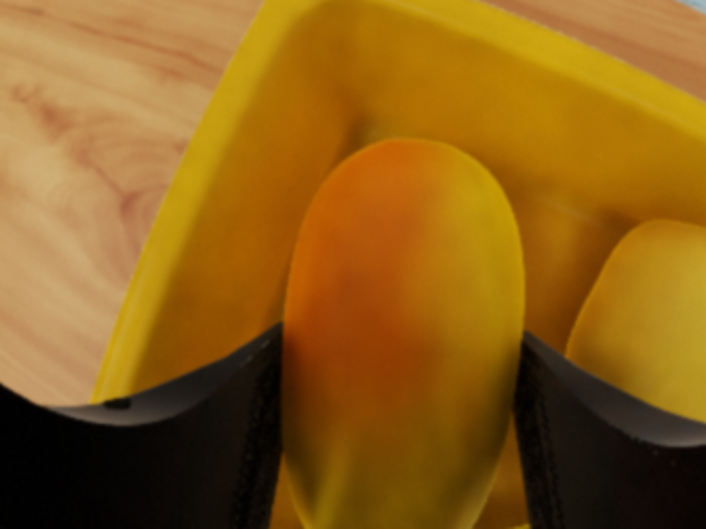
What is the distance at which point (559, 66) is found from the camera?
0.11 meters

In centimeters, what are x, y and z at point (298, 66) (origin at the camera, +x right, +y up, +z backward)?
(-1.5, 5.1, -13.2)

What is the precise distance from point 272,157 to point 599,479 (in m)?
0.11

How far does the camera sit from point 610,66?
11.0cm

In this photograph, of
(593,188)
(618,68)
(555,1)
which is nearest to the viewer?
(618,68)

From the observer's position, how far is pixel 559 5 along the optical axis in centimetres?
17.5

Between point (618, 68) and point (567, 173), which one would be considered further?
point (567, 173)

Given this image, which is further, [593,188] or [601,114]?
[593,188]

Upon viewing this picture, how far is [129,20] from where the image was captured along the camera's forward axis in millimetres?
198

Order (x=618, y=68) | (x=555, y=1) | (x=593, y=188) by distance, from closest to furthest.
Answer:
(x=618, y=68), (x=593, y=188), (x=555, y=1)

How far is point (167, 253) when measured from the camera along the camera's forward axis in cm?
12.1

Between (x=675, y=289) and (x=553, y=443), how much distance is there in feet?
0.17

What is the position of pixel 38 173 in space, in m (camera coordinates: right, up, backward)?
(-0.132, 0.035, -0.199)

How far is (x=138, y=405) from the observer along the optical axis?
81 mm

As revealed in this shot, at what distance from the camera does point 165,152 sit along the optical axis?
191 millimetres

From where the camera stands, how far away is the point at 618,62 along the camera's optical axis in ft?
0.36

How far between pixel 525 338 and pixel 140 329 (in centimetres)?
9.4

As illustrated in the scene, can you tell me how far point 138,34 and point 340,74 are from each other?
0.10m

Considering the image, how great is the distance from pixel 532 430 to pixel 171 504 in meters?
0.08

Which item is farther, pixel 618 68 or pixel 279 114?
pixel 279 114

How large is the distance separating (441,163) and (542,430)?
0.06 meters

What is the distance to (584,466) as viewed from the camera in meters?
0.08

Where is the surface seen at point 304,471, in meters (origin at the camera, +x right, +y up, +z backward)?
(-0.012, -0.048, -0.121)
